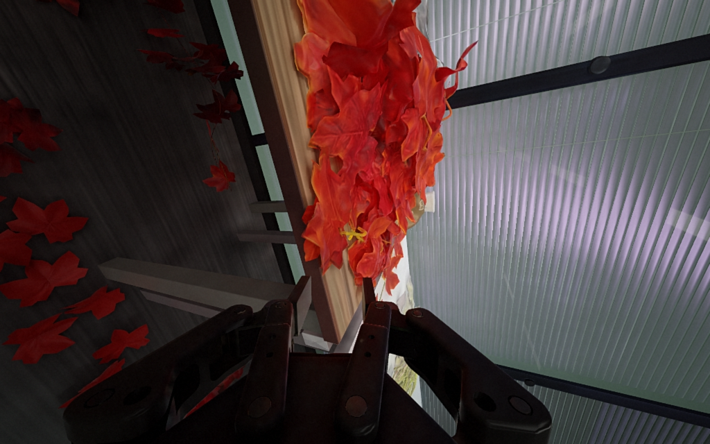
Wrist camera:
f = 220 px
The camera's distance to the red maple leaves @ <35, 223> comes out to 48 centimeters.
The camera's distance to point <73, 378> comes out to 56 centimeters.
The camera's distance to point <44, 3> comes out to 52 centimeters.
